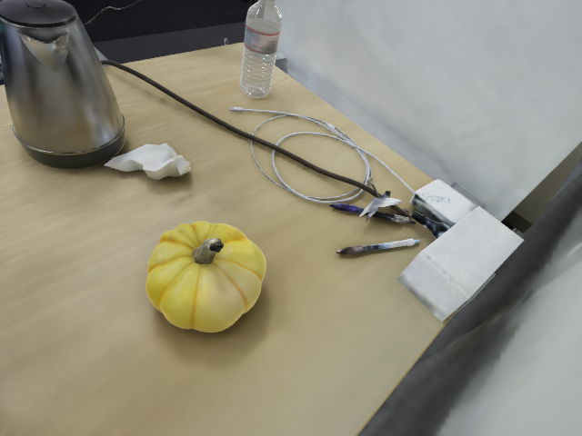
**which is deeper the white box near (450, 256) or the pen near (385, 216)**
The pen.

**Pick the farther one: the white crumpled tissue or the white charging cable near (263, 111).**
The white charging cable.

**What's the distance between the white charging cable near (263, 111) and the pen near (385, 216)? Answer in mm.**
317 mm.

**Is it the yellow pumpkin or the clear water bottle that's farther from the camera?**
The clear water bottle.

